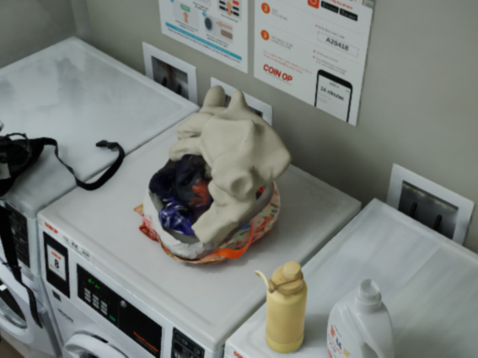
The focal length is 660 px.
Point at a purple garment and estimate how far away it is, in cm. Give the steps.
Pixel: (176, 214)
Edge pixels: (173, 230), (184, 207)
Size in pixels = √((184 − 173)² + (230 − 207)²) = 25 px
Physical size ≈ 6.8 cm
Depth = focal length × physical size / size in pixels = 660 × 6.8 / 25 = 179.5 cm
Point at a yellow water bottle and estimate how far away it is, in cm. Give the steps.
Pixel: (280, 294)
Edge pixels: (266, 312), (306, 306)
Size in pixels = √((306 − 266)² + (312 − 306)²) = 40 px
Physical size ≈ 9.3 cm
Depth = focal length × physical size / size in pixels = 660 × 9.3 / 40 = 153.5 cm
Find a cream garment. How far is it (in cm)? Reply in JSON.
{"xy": [228, 150], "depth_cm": 161.2}
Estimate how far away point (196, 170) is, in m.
1.695
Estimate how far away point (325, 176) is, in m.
2.290
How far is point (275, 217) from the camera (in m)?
1.845
